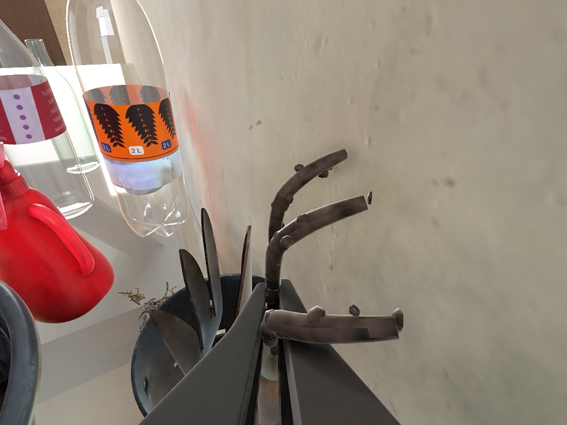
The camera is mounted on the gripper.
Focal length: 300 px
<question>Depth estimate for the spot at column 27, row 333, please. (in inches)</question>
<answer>Approximately 7.7 inches.</answer>
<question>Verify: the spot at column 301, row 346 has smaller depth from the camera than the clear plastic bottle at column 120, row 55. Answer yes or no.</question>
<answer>yes</answer>
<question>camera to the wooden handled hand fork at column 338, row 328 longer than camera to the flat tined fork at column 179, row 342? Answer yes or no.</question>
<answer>no</answer>
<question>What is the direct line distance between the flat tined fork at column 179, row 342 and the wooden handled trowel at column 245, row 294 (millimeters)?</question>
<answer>They're about 39 millimeters apart.</answer>
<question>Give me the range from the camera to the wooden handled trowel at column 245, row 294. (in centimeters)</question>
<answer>It's about 12.8 centimeters away.</answer>
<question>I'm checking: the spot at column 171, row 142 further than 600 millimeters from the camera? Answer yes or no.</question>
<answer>no</answer>
